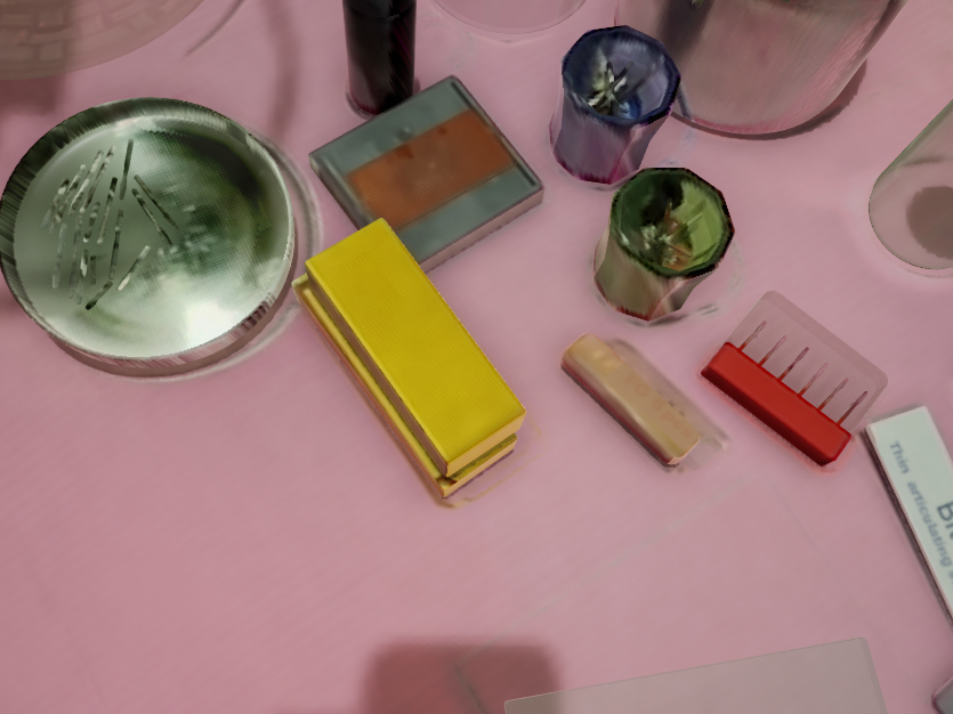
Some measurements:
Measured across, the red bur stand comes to 40 mm.
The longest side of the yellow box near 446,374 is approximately 65 mm.
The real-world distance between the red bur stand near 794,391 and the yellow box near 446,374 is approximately 93 mm.
